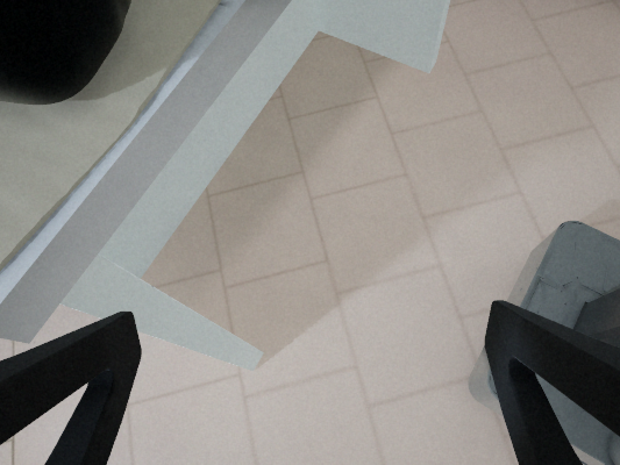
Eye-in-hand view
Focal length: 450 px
Prompt: Distance between the spot at pixel (147, 11) and the spot at pixel (15, 15) please
Report lengths in centimeters. Tell me briefly.
Response: Just about 17.0 cm.

Prompt: Which one is closer up, the spot at pixel (147, 11) or the spot at pixel (31, 183)? Tell me briefly.
Response: The closer one is the spot at pixel (31, 183).

Prompt: Tell me how far into the scene the spot at pixel (585, 460) sits, measured from the camera. Report lengths in centimeters. Tell me briefly.
Response: Estimated at 100.7 cm.

Prompt: What is the distance between the camera and the spot at pixel (90, 330), in centimeters? Tell me briefly.
Response: About 9.6 cm from the camera.

Prompt: Work out how far the spot at pixel (15, 15) is from the camera's viewpoint. Report lengths in centimeters. Tell me briefly.
Response: Close to 31.1 cm.

Prompt: Could you estimate how far the spot at pixel (80, 74) is from the camera, in centimeters? Tell me briefly.
Response: About 38.8 cm.

Prompt: What's the distance to the spot at pixel (99, 446) from the camera position, in centimeters? Tell me briefly.
Response: It's 9.8 cm away.

